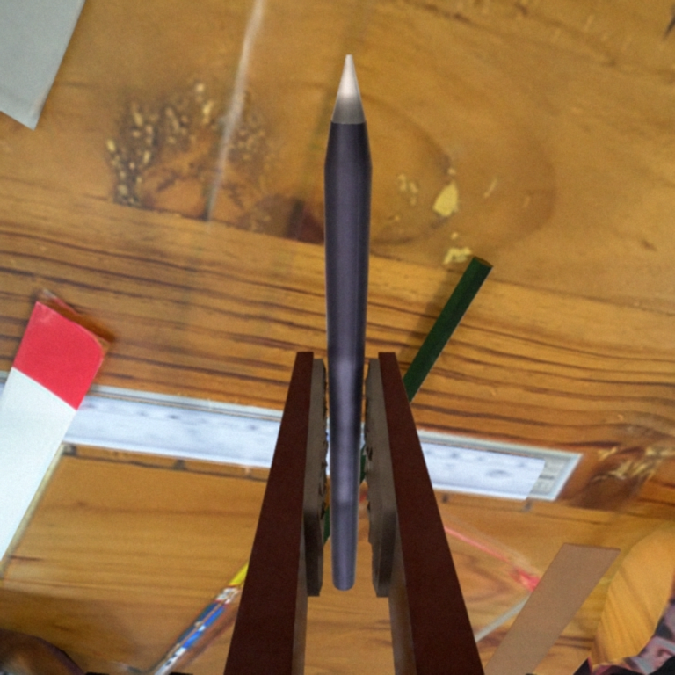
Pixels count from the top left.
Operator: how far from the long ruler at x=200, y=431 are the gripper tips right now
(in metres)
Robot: Measured from the fingertips, the long ruler at x=200, y=431 is 0.100 m away.
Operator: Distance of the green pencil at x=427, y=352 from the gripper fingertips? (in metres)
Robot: The gap between the jaw tips and the green pencil at x=427, y=352 is about 0.069 m.
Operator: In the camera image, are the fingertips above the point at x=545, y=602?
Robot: Yes.
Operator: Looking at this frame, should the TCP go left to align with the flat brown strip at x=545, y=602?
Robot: No
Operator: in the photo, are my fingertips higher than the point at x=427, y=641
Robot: Yes.
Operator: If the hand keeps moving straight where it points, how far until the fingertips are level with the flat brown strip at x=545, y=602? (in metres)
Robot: Along the tool axis, the flat brown strip at x=545, y=602 sits beyond the tool tip by 0.061 m.
